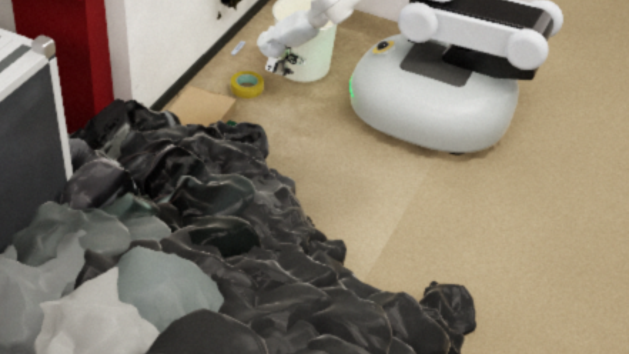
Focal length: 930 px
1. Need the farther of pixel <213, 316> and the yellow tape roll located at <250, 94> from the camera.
yellow tape roll located at <250, 94>
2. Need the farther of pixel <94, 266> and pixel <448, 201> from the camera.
pixel <448, 201>
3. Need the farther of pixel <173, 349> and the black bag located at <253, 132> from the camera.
black bag located at <253, 132>
